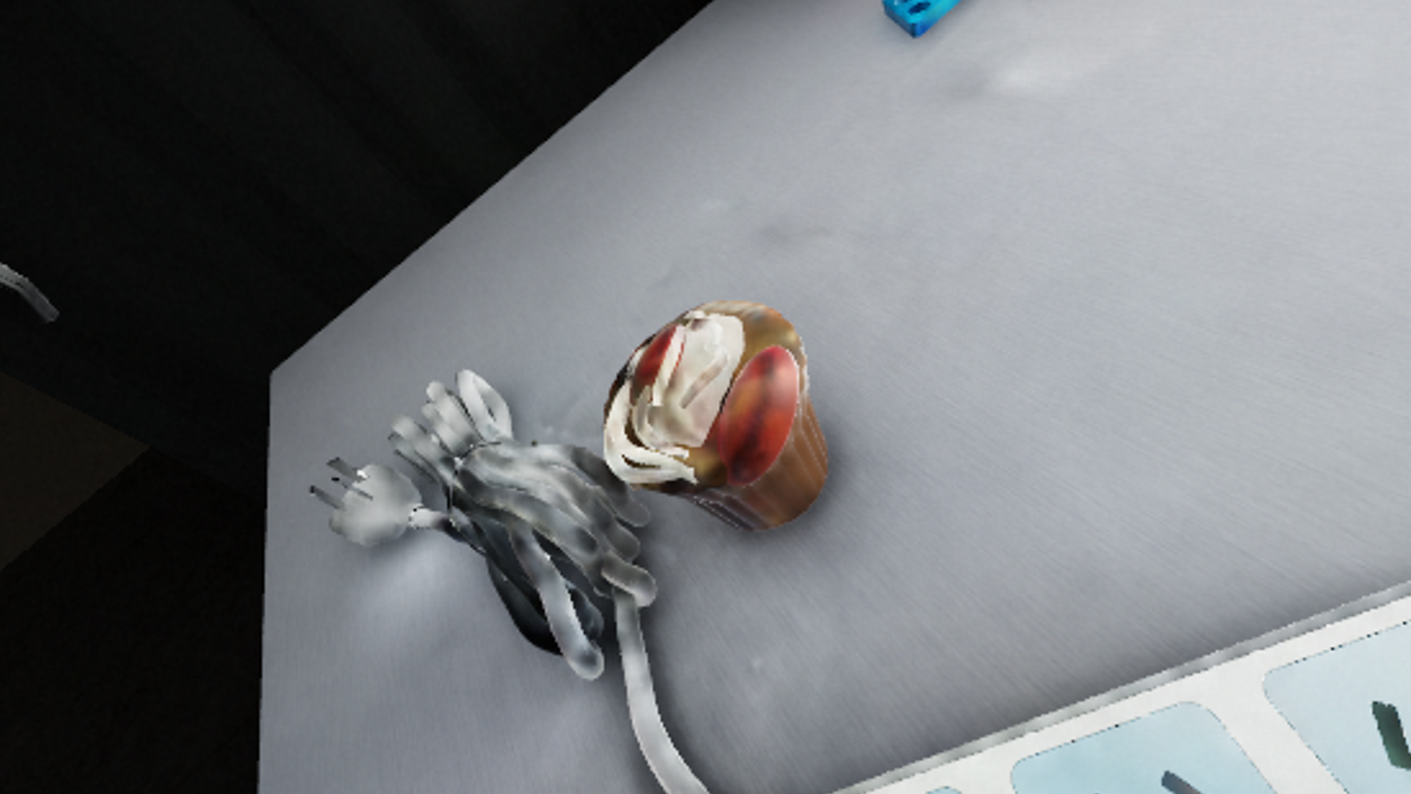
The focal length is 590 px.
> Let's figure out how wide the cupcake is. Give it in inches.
2.5 inches
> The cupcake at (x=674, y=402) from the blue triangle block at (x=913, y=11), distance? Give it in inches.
12.3 inches
